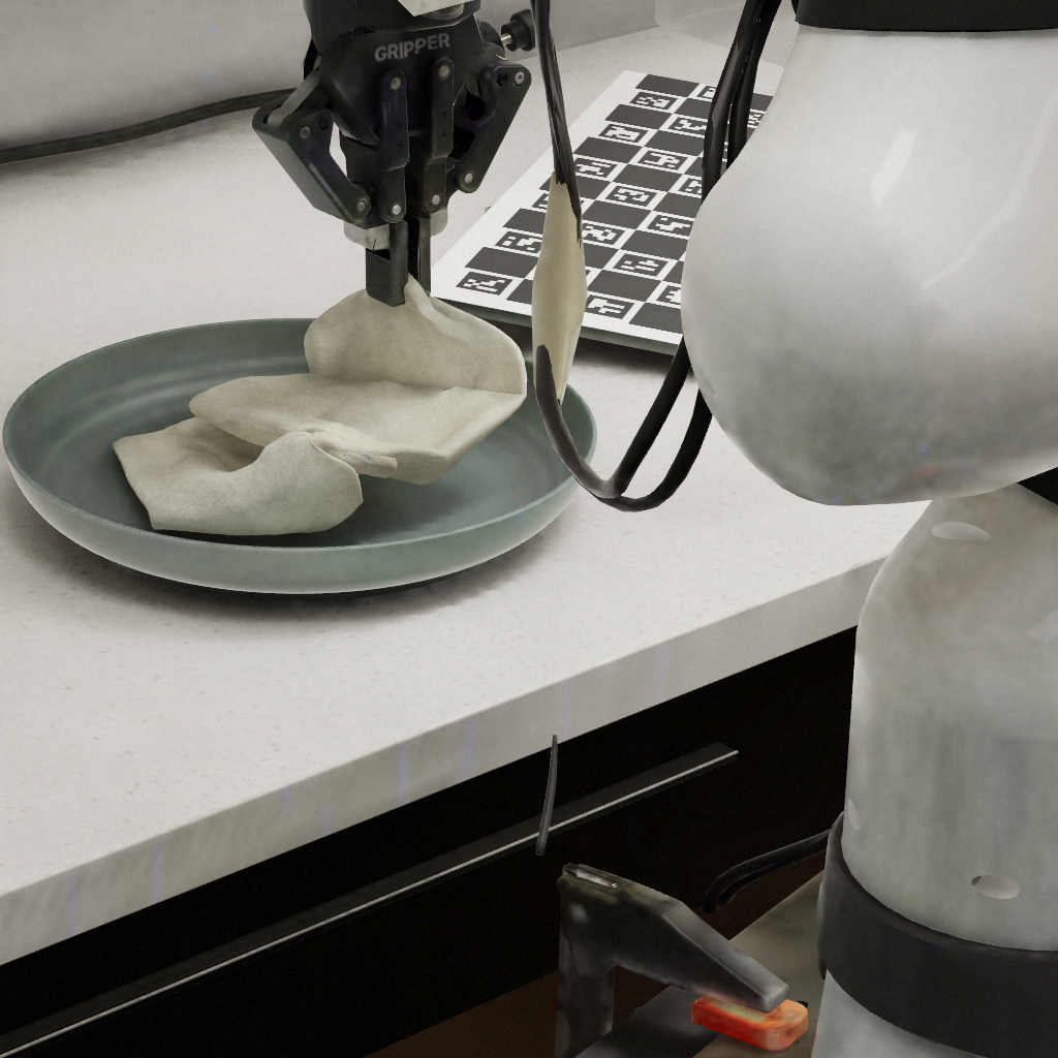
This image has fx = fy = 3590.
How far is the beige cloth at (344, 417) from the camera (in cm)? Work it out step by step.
True size: about 16.4 cm
Endpoints: (166, 529), (492, 325)
Size in pixels = sqrt((492 - 166)^2 + (529 - 325)^2) = 385 px
Depth = focal length * true size / size in pixels = 3590 * 16.4 / 385 = 152.9 cm
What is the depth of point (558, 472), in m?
1.524
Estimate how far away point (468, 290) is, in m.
1.690
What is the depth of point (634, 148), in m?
1.890
